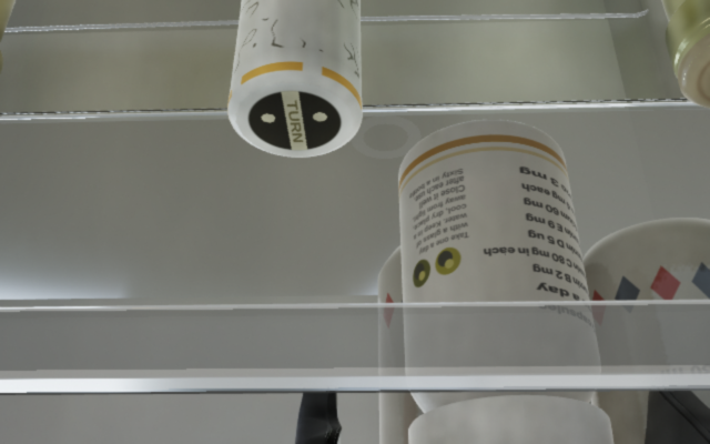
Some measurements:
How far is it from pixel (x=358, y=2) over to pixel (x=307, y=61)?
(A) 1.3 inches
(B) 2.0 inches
(A)
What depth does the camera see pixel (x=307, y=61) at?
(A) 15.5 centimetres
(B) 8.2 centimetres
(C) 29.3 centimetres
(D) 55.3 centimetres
(A)
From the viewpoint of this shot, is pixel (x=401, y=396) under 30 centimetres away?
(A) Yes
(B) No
(A)
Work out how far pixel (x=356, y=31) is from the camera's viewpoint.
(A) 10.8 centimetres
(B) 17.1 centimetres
(B)
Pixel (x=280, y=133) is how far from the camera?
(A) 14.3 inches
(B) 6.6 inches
(B)
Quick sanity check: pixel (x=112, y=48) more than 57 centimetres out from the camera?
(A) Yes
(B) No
(B)
